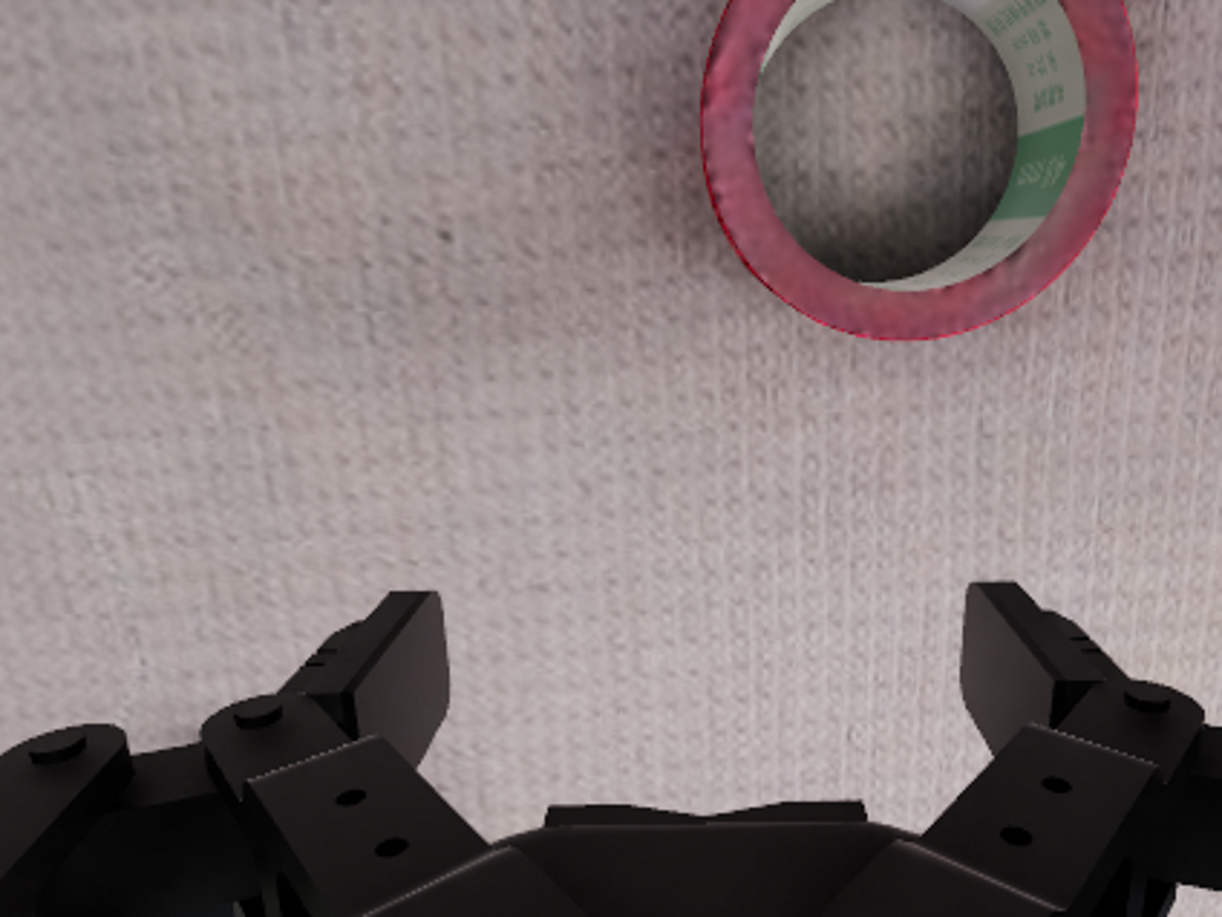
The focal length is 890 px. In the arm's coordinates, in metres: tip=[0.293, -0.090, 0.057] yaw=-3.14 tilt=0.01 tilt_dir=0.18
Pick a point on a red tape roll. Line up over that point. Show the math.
Red tape roll: pixel (1067, 151)
Where the gripper would land: (706, 456)
Error right in the picture ≈ 0.086 m
Error up in the picture ≈ 0.082 m
Picture right, in the arm's axes = (cos(yaw), sin(yaw)) = (cos(-3.14), sin(-3.14)) = (-1.000, -0.002)
Picture up, in the arm's axes = (-sin(yaw), cos(yaw)) = (0.002, -1.000)
Move = error right × picture right + error up × picture up = 0.086 × (-1.000, -0.002) + 0.082 × (0.002, -1.000) = (-0.086, -0.082) m
New position = tip + move = (0.293, -0.090) + (-0.086, -0.082) = (0.207, -0.172) m
Distance to move = √((-0.086)² + (-0.082)²) = 0.119 m
Lined up already (within 0.02 m)? 0.119 ≥ 0.02, so no
